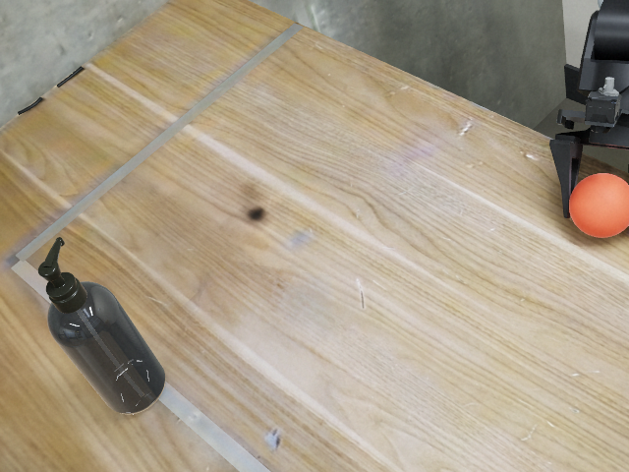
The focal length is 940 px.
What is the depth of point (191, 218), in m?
1.07
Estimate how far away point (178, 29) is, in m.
1.31
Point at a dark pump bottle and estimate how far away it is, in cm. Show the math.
Location: (117, 376)
Opposite edges: (66, 353), (122, 307)
Size in the image = sqrt((122 - 66)^2 + (353 - 307)^2) = 72 px
True size: about 6.3 cm
Depth = focal length * true size / size in the image = 940 * 6.3 / 72 = 82.2 cm
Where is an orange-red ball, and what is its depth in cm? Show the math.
Location: (587, 202)
Opposite edges: (599, 173), (599, 237)
Size in the image = 237 - 173 = 64 px
True size: about 6.1 cm
Depth = focal length * true size / size in the image = 940 * 6.1 / 64 = 89.6 cm
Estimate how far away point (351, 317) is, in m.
0.93
